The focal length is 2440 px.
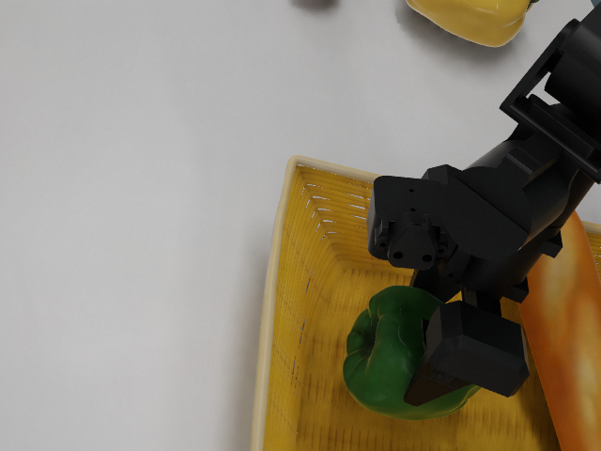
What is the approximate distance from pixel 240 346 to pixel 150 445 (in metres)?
0.100

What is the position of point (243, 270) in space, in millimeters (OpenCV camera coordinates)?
(-40, 31, 1701)

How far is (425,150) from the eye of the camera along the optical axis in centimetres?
178.0

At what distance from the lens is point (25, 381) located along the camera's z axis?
1.628 metres

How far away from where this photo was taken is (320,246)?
5.510 feet

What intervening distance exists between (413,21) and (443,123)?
9.2 centimetres

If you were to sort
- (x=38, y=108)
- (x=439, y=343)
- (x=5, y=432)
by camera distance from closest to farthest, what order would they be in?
1. (x=439, y=343)
2. (x=5, y=432)
3. (x=38, y=108)

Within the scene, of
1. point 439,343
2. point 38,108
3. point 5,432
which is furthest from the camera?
point 38,108

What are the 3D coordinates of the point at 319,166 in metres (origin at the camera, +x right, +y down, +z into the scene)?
(0.013, -0.040, 1.654)

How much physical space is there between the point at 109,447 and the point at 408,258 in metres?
0.259

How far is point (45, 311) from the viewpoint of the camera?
5.437 feet

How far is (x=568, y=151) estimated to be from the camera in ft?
4.742

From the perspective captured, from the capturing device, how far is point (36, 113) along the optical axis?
173.7cm

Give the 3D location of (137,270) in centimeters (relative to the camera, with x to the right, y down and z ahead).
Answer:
(-11.3, 3.1, 168.6)

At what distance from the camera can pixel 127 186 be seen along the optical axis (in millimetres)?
1719

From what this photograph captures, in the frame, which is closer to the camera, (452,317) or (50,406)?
(452,317)

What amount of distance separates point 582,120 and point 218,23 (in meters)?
0.401

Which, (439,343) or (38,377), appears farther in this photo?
(38,377)

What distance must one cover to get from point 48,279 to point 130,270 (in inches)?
2.28

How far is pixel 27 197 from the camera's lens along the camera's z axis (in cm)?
170.0

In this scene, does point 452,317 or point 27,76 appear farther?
point 27,76

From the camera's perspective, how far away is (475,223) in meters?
1.426

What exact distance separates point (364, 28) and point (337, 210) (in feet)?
0.672
